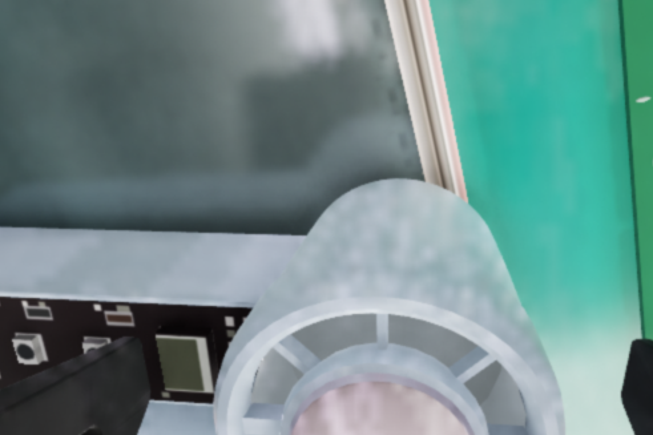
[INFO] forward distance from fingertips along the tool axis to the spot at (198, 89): 5 centimetres
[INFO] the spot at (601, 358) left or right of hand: Right
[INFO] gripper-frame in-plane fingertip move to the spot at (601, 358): Right 7 centimetres, down 4 centimetres
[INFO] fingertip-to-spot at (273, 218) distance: 6 centimetres
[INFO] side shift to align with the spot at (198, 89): Left 5 centimetres
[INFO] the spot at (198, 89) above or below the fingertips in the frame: Above
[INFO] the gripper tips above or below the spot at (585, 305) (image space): Below
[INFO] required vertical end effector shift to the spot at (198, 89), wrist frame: Up 4 centimetres
